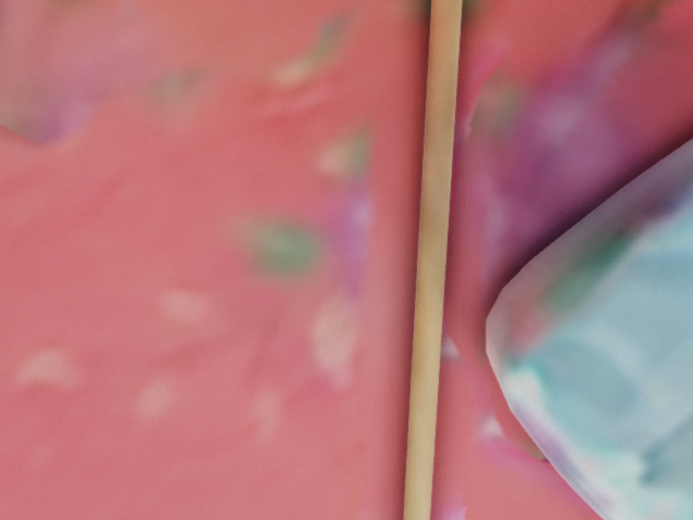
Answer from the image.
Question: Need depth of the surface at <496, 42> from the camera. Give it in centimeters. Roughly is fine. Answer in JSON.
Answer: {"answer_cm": 32}

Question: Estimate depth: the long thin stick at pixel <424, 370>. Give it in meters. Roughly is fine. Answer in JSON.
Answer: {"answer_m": 0.35}

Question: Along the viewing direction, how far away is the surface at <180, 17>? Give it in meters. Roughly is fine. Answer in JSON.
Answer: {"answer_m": 0.31}

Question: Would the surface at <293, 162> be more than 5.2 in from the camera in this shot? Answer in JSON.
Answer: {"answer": true}

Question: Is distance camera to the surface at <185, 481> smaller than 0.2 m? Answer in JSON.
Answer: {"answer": false}

